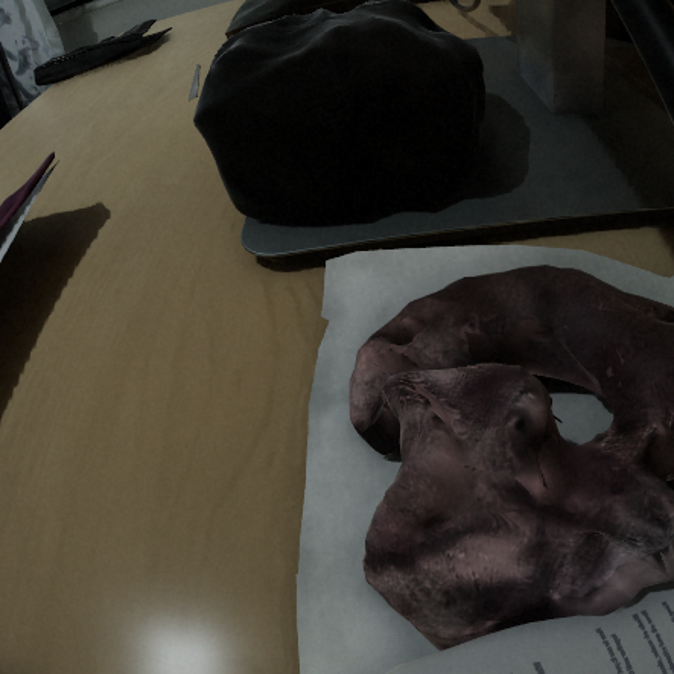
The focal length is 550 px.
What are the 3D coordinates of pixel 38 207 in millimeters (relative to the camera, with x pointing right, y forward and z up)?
(-186, 300, 79)

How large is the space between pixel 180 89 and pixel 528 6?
0.290 meters

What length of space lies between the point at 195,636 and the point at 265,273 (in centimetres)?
12.9

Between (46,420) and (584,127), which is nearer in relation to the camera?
(46,420)

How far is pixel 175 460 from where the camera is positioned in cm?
14.7

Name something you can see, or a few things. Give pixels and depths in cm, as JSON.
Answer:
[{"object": "black folded pouch", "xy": [70, 61], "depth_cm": 58.7}, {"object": "purple scrunchie", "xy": [475, 443], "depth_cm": 9.9}]

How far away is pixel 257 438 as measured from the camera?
14.7cm

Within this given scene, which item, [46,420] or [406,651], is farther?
[46,420]

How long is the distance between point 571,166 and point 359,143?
0.295 feet

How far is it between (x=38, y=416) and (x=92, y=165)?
21.9 cm

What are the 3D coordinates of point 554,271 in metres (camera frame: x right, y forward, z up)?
(0.056, 0.132, 0.017)

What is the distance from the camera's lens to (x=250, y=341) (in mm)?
175

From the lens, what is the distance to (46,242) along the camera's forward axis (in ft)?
0.860

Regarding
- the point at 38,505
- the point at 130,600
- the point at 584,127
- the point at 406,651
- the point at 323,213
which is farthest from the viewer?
the point at 584,127

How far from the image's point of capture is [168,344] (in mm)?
183

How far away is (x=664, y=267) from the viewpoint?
0.533 feet

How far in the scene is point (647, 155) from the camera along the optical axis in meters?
0.200

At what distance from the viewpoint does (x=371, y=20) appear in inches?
7.18
